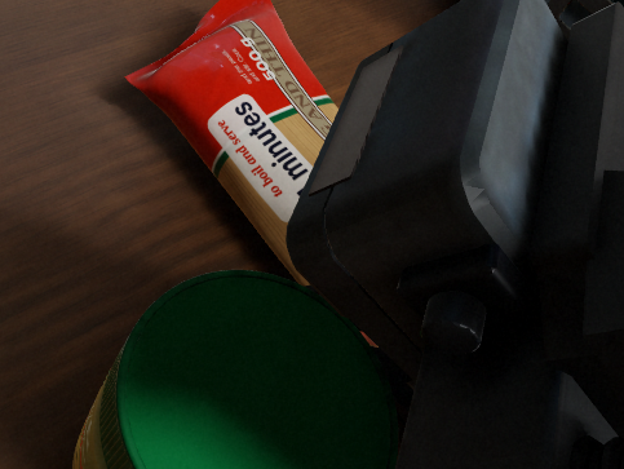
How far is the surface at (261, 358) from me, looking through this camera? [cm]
The depth is 14.2 centimetres.
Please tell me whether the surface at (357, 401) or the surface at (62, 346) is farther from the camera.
It's the surface at (62, 346).
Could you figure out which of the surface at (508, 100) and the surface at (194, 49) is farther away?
The surface at (194, 49) is further.
